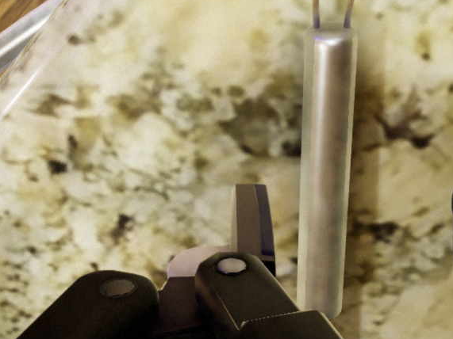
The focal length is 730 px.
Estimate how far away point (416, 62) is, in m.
0.263
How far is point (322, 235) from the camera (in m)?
0.270
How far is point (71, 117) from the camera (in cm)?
27.7
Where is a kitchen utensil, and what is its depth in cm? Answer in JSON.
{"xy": [319, 163], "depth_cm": 25.9}
